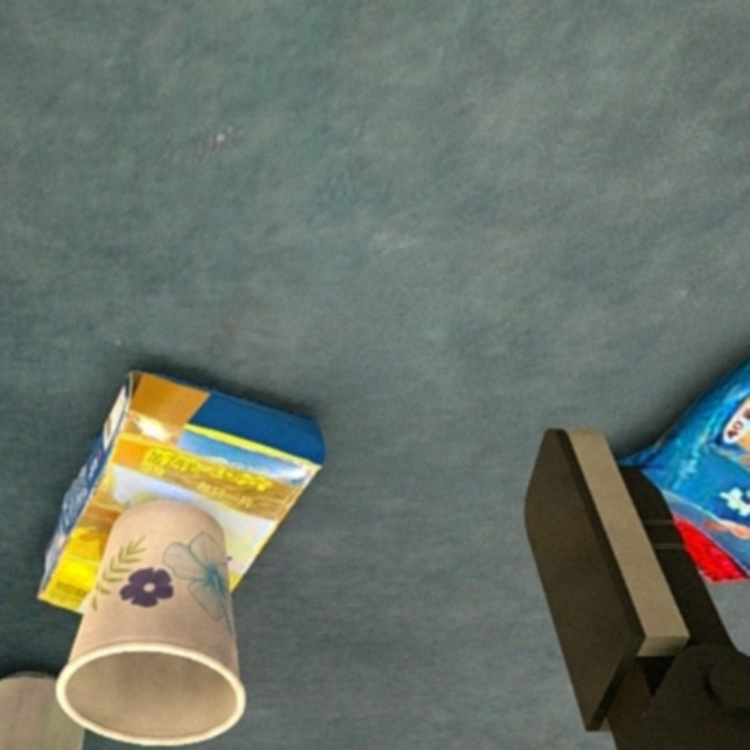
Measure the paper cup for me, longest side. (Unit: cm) 9.8
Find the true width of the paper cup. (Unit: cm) 6.4
